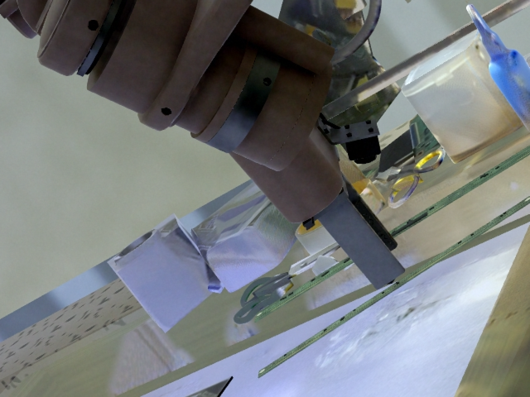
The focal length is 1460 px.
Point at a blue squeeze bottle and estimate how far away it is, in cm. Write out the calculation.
Position in the image: (508, 77)
Edges: (490, 74), (520, 54)
Size in pixels = sqrt((520 - 490)^2 + (74 - 54)^2) = 36 px
True size ≈ 2.9 cm
Depth = focal length * true size / size in pixels = 1460 * 2.9 / 36 = 117.6 cm
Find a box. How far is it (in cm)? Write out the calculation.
Position in the image: (175, 273)
Edges: (139, 236), (195, 307)
Size in pixels = sqrt((195 - 139)^2 + (307 - 236)^2) = 90 px
True size ≈ 9.4 cm
Depth = focal length * true size / size in pixels = 1460 * 9.4 / 90 = 152.5 cm
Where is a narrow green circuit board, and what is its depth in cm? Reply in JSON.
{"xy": [511, 211], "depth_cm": 107.8}
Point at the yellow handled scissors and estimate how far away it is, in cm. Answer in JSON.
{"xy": [411, 172], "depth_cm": 130.0}
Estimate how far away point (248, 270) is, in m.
1.381
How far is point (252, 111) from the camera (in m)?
0.726
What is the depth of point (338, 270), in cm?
122.2
